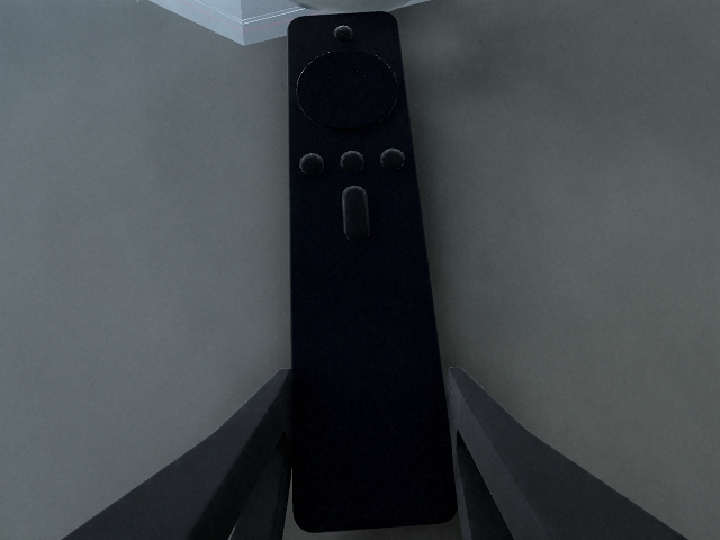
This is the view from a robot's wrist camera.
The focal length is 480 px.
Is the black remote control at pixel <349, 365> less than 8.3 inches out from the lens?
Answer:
yes
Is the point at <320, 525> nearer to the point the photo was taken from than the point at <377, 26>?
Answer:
yes
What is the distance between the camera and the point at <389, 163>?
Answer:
~5.3 inches
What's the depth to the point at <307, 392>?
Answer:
~4.5 inches
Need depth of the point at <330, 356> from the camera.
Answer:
~4.6 inches
